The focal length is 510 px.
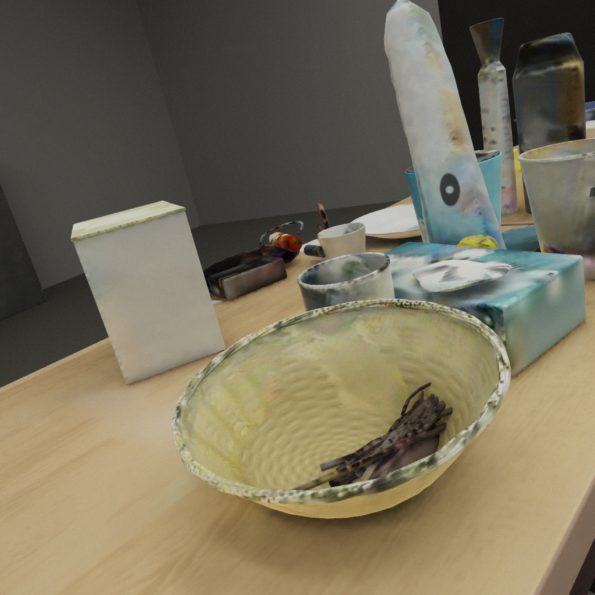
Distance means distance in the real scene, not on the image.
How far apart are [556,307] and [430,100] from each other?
0.875ft

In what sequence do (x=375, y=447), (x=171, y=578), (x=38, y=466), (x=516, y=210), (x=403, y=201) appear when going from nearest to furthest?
(x=171, y=578)
(x=375, y=447)
(x=38, y=466)
(x=516, y=210)
(x=403, y=201)

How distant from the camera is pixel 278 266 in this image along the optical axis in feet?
2.49

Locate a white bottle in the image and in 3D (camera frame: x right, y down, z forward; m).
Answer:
(497, 96), at (0.299, -0.300, 0.765)

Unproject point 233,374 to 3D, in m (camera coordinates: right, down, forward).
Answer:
(-0.047, 0.056, 0.373)

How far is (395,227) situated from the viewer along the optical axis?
904 mm

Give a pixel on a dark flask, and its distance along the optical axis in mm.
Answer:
(538, 96), 711 mm

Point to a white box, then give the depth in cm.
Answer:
[119,261], 50.0 cm

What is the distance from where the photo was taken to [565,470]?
0.29 m

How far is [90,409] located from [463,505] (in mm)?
363

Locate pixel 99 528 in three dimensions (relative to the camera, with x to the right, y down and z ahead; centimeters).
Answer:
(-12.7, 14.8, 32.8)

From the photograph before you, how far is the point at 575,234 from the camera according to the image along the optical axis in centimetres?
49.7

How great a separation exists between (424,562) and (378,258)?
0.26 meters

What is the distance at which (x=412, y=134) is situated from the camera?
0.57 m

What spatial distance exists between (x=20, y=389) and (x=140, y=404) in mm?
203

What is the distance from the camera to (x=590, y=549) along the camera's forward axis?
0.33 metres

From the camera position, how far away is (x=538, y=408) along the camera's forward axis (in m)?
0.34

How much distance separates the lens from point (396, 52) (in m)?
0.55

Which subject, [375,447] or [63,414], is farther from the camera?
[63,414]

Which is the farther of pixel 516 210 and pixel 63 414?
pixel 516 210
